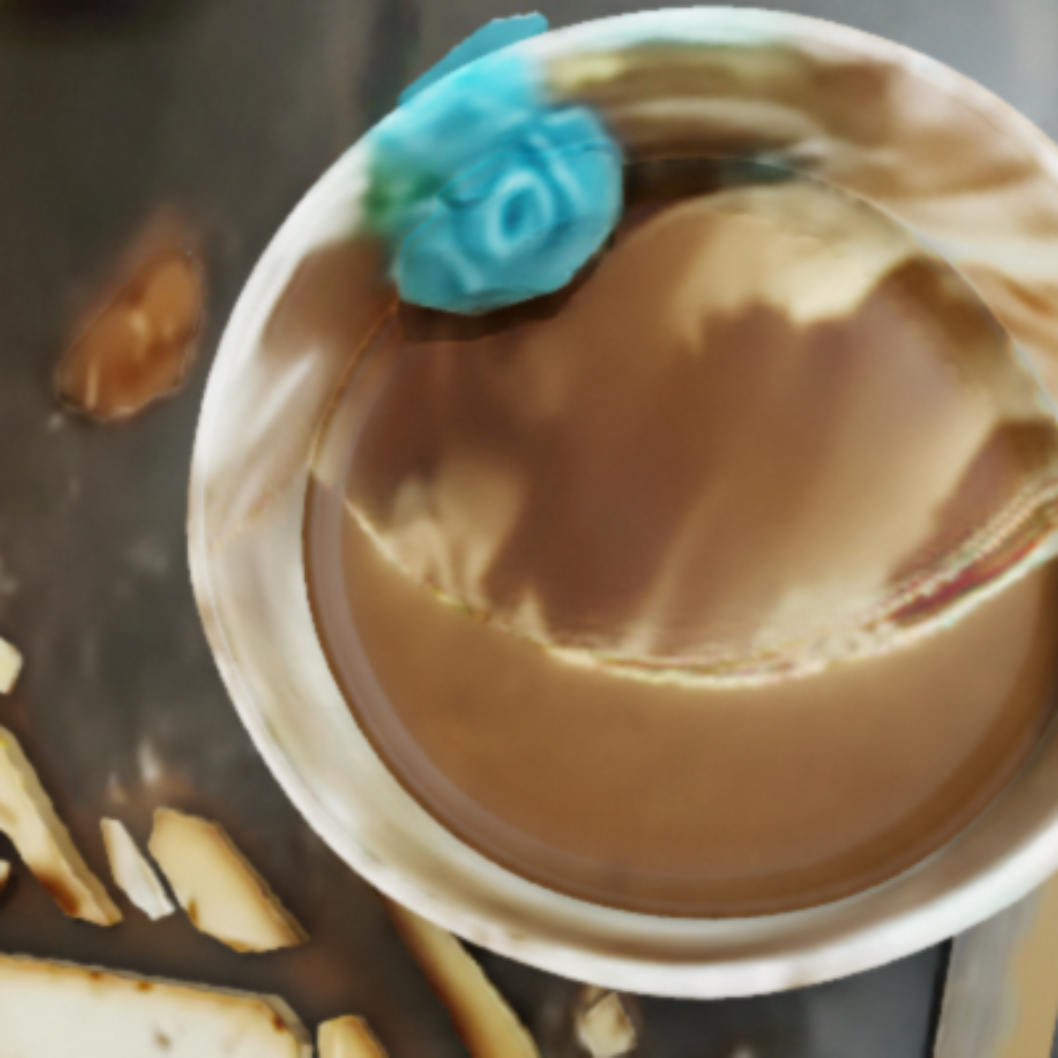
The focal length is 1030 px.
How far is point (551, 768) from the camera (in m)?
0.206
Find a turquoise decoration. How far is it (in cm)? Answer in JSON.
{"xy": [509, 255], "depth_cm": 21.3}
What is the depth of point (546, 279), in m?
0.214
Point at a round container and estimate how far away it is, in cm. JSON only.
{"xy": [757, 477], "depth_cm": 20.3}
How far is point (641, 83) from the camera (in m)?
0.196
